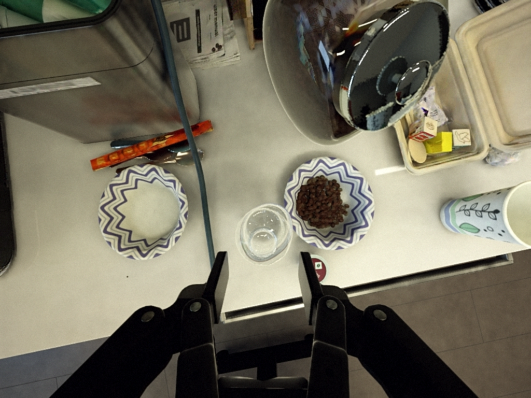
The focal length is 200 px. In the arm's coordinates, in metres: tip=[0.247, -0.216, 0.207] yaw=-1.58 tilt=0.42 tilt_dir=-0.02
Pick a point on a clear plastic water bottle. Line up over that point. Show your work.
Clear plastic water bottle: pixel (254, 232)
Going straight down, the gripper lands at: (264, 230)
Error right in the image ≈ -0.009 m
Error up in the image ≈ 0.015 m
Image right, in the arm's axes = (cos(yaw), sin(yaw)) = (cos(-1.58), sin(-1.58)) = (-0.009, -1.000)
Image up, in the arm's axes = (-sin(yaw), cos(yaw)) = (1.000, -0.009)
Move = error right × image right + error up × image up = -0.009 × (-0.009, -1.000) + 0.015 × (1.000, -0.009) = (0.015, 0.009) m
New position = tip + move = (0.247, -0.216) + (0.015, 0.009) = (0.262, -0.207) m
Length of the move = √(0.015² + 0.009²) = 0.017 m
Already lined up (within 0.02 m)? 0.017 < 0.02, so yes
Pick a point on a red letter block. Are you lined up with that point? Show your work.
Red letter block: pixel (425, 125)
Going straight down, the gripper lands at: (264, 230)
Error right in the image ≈ 0.262 m
Error up in the image ≈ 0.172 m
Image right, in the arm's axes = (cos(yaw), sin(yaw)) = (cos(-1.58), sin(-1.58)) = (-0.009, -1.000)
Image up, in the arm's axes = (-sin(yaw), cos(yaw)) = (1.000, -0.009)
Move = error right × image right + error up × image up = 0.262 × (-0.009, -1.000) + 0.172 × (1.000, -0.009) = (0.170, -0.264) m
New position = tip + move = (0.247, -0.216) + (0.170, -0.264) = (0.417, -0.480) m
Length of the move = √(0.170² + (-0.264)²) = 0.314 m
Lined up (within 0.02 m)? 0.314 ≥ 0.02, so no
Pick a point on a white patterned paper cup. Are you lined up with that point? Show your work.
White patterned paper cup: pixel (492, 214)
Going straight down, the gripper lands at: (264, 230)
Error right in the image ≈ 0.307 m
Error up in the image ≈ 0.029 m
Image right, in the arm's axes = (cos(yaw), sin(yaw)) = (cos(-1.58), sin(-1.58)) = (-0.009, -1.000)
Image up, in the arm's axes = (-sin(yaw), cos(yaw)) = (1.000, -0.009)
Move = error right × image right + error up × image up = 0.307 × (-0.009, -1.000) + 0.029 × (1.000, -0.009) = (0.026, -0.307) m
New position = tip + move = (0.247, -0.216) + (0.026, -0.307) = (0.273, -0.523) m
Length of the move = √(0.026² + (-0.307)²) = 0.308 m
Lined up (within 0.02 m)? 0.308 ≥ 0.02, so no
